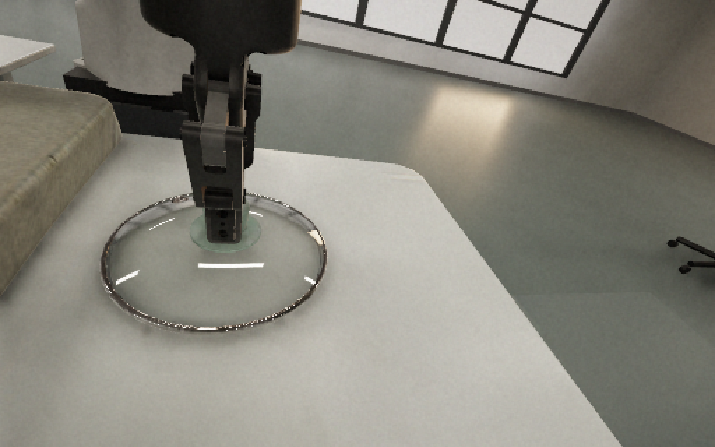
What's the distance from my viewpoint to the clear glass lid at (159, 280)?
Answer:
20.8 cm
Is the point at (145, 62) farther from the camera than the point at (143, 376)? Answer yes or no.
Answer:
Yes
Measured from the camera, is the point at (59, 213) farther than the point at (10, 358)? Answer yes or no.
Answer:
Yes
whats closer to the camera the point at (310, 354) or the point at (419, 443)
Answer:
The point at (419, 443)
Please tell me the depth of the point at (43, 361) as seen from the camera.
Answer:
17.4 cm
